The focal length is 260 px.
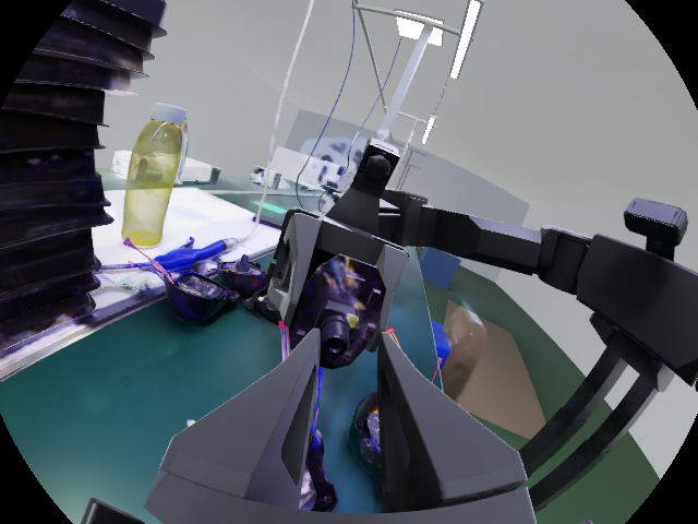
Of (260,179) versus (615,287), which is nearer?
(615,287)

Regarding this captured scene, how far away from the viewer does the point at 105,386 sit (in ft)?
0.452

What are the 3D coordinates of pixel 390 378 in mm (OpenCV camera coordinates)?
(13, 37, 77)

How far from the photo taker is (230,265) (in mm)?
386

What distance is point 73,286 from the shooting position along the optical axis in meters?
0.154

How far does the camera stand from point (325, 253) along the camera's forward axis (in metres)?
0.208

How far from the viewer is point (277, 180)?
164.2 cm

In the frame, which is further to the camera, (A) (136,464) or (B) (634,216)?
(B) (634,216)

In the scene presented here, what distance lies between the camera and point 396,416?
8.5 centimetres

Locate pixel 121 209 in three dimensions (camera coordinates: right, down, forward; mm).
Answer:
(-515, -120, 427)

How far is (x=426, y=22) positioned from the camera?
1023 millimetres

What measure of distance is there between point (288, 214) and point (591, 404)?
1.923ft

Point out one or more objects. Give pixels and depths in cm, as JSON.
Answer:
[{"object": "black tray", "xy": [93, 111], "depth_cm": 11.2}]

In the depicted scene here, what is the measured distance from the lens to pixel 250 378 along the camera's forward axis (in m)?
0.241

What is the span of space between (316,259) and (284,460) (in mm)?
155

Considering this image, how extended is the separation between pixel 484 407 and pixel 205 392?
1.904m

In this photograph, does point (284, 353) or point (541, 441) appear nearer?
point (284, 353)

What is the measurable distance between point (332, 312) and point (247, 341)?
22.3 centimetres
